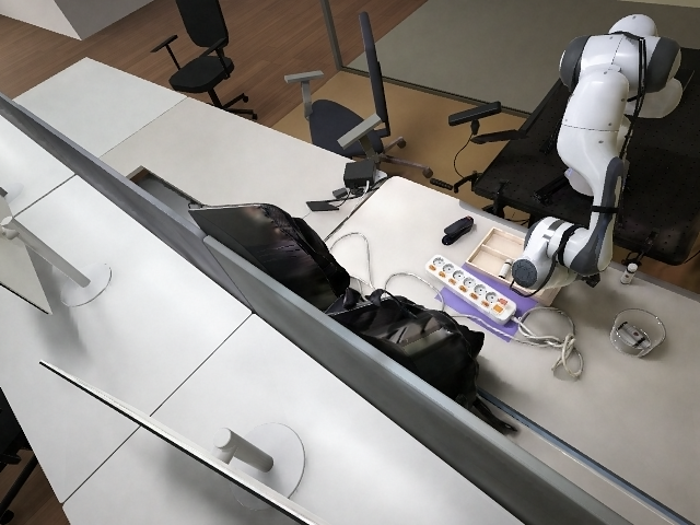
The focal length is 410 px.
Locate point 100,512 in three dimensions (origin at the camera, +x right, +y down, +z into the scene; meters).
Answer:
(-0.697, 0.697, 1.139)

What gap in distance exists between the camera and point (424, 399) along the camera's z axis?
0.76 meters

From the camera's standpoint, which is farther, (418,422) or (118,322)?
(118,322)

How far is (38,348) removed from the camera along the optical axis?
1556 millimetres

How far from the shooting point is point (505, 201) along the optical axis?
1492mm

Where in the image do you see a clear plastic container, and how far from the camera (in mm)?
[646, 322], 1103 mm

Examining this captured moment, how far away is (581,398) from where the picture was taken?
1060mm

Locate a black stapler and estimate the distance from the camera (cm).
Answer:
[464, 229], 144.8 cm

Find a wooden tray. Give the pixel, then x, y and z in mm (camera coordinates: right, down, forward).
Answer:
(489, 246), at (479, -54, 1401)

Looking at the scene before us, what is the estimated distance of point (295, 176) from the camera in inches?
73.36

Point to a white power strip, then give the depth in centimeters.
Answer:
(450, 276), 132.0 centimeters

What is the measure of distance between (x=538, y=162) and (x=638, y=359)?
31.01 inches

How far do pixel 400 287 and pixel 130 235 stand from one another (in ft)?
4.18

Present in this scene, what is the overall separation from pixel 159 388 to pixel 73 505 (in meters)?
0.37

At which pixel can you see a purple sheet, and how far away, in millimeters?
(458,305), 1294 millimeters

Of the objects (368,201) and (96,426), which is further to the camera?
(368,201)

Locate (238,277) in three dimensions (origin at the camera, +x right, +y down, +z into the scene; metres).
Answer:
(-0.319, 0.042, 1.172)

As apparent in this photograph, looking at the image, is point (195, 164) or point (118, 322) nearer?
point (118, 322)

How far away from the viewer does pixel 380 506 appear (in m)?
1.01

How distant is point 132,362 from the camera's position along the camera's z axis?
142.5 centimetres

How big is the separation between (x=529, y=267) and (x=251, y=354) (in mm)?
892

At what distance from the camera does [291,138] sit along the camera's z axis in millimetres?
2057

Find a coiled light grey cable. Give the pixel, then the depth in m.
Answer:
(567, 345), 1.050 m
